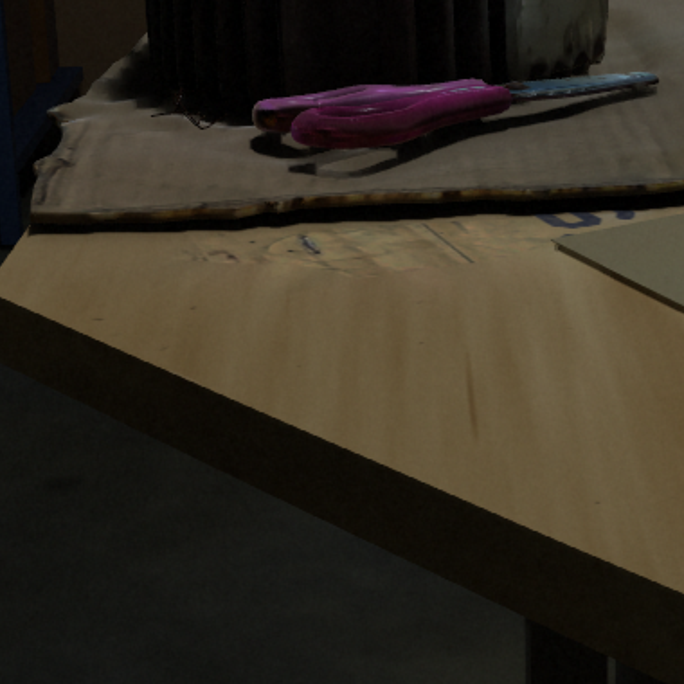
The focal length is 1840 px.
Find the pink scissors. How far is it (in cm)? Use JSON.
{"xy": [337, 112], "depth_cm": 54.0}
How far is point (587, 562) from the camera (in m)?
0.316
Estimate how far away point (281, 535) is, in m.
1.939
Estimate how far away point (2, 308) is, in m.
0.447
